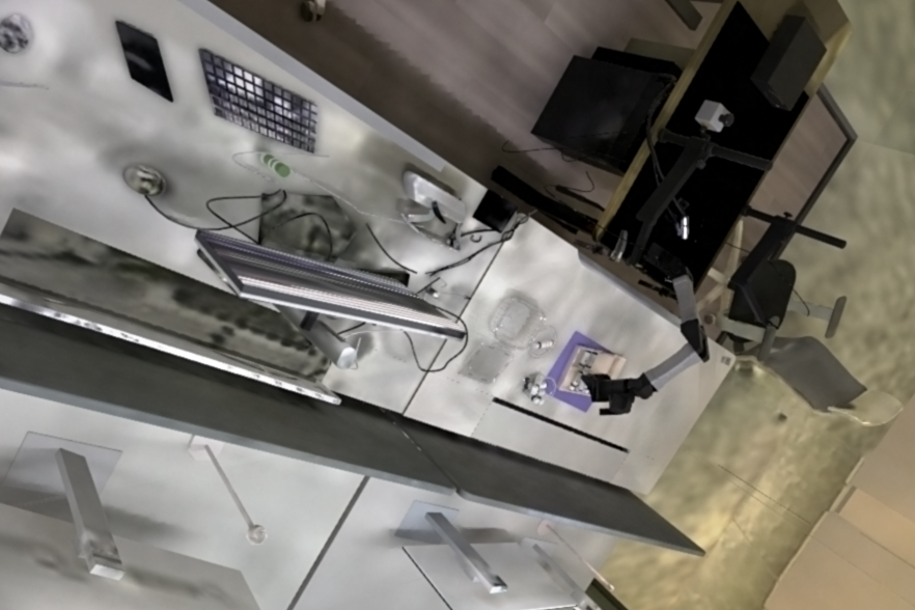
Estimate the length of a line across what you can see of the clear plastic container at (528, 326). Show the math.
True size: about 32.7 cm
Opposite edges: (478, 381), (530, 302)
Size in pixels = sqrt((530 - 478)^2 + (381 - 302)^2) = 95 px
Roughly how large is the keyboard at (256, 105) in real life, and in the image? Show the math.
True size: about 29.0 cm
Opposite edges: (205, 80), (316, 135)
Size in pixels = sqrt((316 - 205)^2 + (135 - 80)^2) = 124 px
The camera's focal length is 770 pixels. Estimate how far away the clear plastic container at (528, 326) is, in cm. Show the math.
Depth = focal length * true size / size in pixels = 770 * 32.7 / 95 = 265.0 cm
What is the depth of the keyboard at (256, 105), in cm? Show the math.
Depth = focal length * true size / size in pixels = 770 * 29.0 / 124 = 180.1 cm
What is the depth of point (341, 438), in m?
2.104
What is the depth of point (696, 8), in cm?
340.0
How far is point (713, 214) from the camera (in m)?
2.923
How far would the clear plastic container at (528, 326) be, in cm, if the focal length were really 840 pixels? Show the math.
Depth = focal length * true size / size in pixels = 840 * 32.7 / 95 = 289.1 cm
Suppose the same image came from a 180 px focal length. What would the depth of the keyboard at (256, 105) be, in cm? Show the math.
Depth = focal length * true size / size in pixels = 180 * 29.0 / 124 = 42.1 cm
